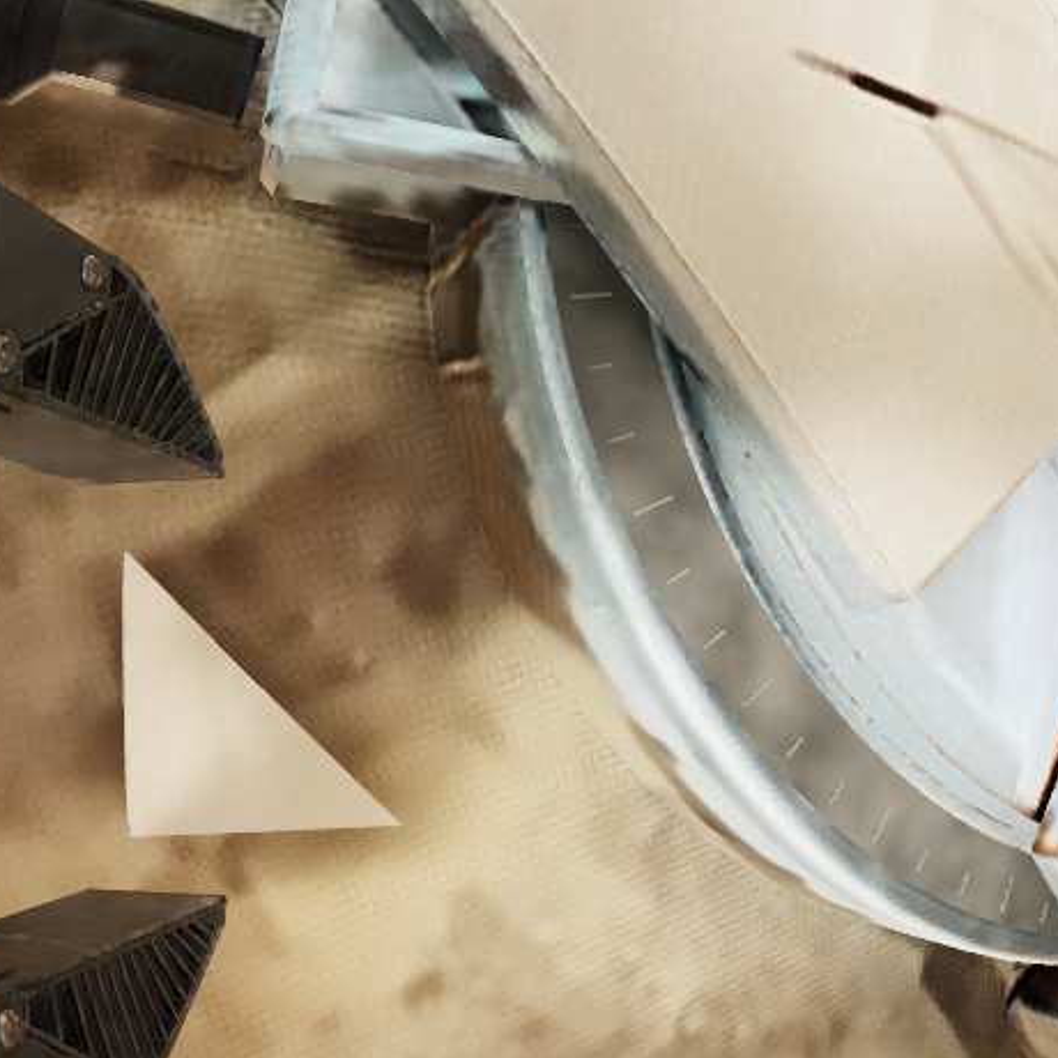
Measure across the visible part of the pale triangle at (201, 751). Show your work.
True size: about 3.4 cm
Edge pixels: (128, 825), (262, 690)
Size in the image = sqrt((262 - 128)^2 + (825 - 690)^2) = 190 px
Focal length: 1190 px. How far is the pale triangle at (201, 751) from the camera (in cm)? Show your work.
Distance = focal length * true size / size in the image = 1190 * 3.4 / 190 = 21.3 cm
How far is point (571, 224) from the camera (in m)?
0.202
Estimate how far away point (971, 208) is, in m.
0.201
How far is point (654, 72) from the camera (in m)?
0.174
